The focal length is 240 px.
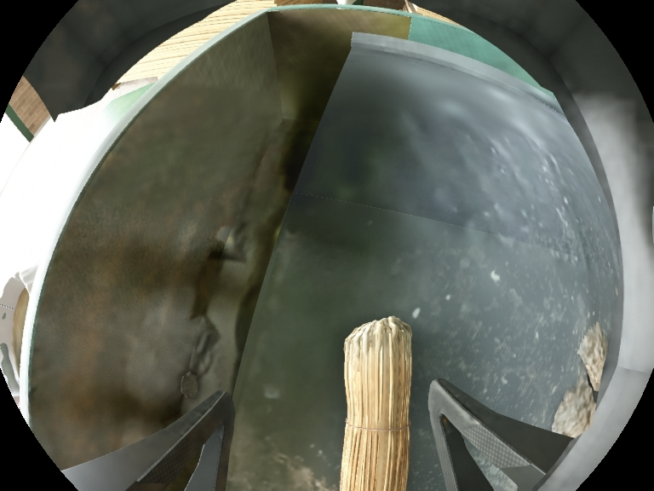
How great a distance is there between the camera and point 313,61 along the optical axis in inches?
14.92

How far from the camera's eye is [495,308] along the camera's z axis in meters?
0.15

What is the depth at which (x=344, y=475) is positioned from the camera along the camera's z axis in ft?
0.30

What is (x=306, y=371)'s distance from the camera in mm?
139

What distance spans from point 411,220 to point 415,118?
141 millimetres

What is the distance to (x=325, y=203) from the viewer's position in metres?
0.19

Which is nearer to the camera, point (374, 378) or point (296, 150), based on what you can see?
point (374, 378)

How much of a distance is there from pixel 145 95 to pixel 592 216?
1.865 ft

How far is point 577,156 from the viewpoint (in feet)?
0.76

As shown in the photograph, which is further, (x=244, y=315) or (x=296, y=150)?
(x=296, y=150)

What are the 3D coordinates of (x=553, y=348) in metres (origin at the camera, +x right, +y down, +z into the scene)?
(0.200, 0.091, 0.131)

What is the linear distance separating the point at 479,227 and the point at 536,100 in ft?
1.27

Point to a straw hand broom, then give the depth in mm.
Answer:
[377, 430], 95 mm

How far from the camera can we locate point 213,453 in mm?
60

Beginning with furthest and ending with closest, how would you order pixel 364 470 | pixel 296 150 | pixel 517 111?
pixel 296 150
pixel 517 111
pixel 364 470

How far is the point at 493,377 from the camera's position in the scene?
13.2 cm

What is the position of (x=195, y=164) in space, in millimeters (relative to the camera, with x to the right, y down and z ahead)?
(-171, -105, 268)

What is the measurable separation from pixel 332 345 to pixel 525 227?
0.697 feet
